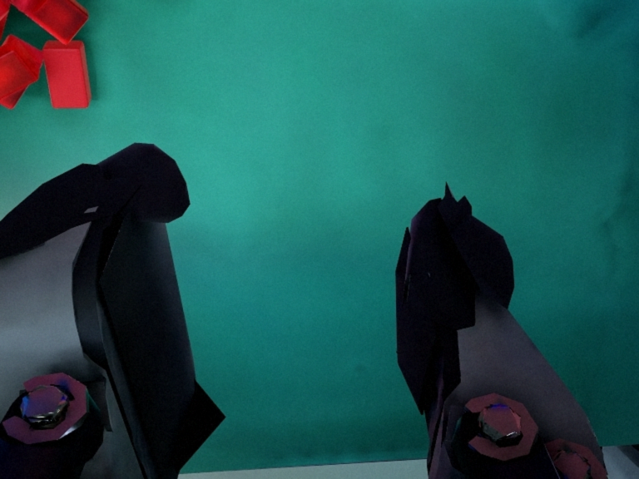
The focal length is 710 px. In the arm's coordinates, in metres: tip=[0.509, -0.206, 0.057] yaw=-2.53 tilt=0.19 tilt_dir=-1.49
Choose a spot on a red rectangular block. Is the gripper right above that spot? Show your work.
Red rectangular block: pixel (76, 91)
Going straight down, the gripper lands at: (257, 15)
Gap right in the picture ≈ -0.061 m
Gap up in the picture ≈ -0.019 m
Picture right, in the arm's axes = (cos(yaw), sin(yaw)) = (cos(-2.53), sin(-2.53)) = (-0.819, -0.574)
Picture up, in the arm's axes = (-sin(yaw), cos(yaw)) = (0.574, -0.819)
Move = gap right * picture right + gap up * picture up = -0.061 * (-0.819, -0.574) + (-0.019) * (0.574, -0.819) = (0.039, 0.051) m
New position = tip + move = (0.509, -0.206) + (0.039, 0.051) = (0.548, -0.155) m
Length of the move = sqrt(0.039^2 + 0.051^2) = 0.064 m
Lined up (within 0.02 m)? 0.064 >= 0.02, so no
